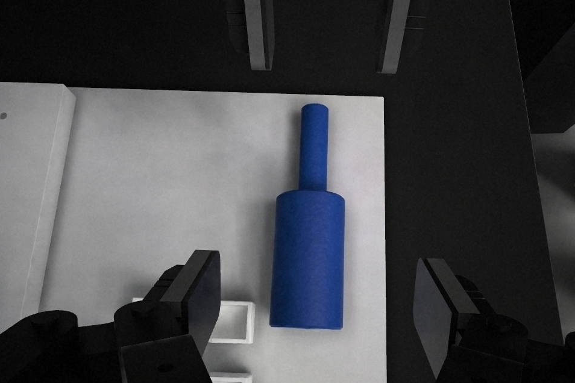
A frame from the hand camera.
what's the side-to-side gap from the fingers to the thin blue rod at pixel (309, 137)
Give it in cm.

left 0.4 centimetres

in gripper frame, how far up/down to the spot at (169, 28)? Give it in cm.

up 8.7 centimetres

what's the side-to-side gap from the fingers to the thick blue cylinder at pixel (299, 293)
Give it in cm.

left 0.8 centimetres

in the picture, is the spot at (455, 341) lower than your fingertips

yes

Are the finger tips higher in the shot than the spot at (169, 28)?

no

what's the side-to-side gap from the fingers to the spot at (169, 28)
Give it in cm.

left 8.7 centimetres

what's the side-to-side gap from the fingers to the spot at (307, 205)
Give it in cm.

left 0.5 centimetres

